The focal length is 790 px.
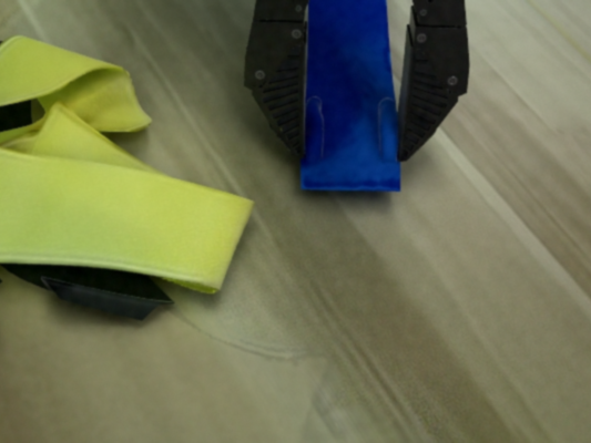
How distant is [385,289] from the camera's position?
1.269ft

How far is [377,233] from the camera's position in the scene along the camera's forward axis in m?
0.405

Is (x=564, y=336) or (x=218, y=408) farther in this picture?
(x=564, y=336)

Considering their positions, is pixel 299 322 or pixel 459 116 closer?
pixel 299 322

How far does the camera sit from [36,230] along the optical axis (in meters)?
0.357

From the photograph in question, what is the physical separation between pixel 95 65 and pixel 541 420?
28.1 centimetres

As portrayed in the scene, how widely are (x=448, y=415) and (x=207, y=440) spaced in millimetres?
107

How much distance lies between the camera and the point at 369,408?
35.2 cm

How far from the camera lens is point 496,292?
0.391 m

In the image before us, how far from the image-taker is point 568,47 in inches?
19.59

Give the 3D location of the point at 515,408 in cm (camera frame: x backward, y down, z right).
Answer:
(-35.7, 8.5, 10.0)

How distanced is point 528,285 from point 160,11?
0.272 meters

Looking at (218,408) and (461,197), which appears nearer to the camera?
(218,408)

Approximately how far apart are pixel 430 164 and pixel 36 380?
230mm

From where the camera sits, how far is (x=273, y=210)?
16.06 inches

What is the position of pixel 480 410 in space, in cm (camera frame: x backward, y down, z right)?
(-35.5, 8.6, 8.4)

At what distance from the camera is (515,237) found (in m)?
0.411

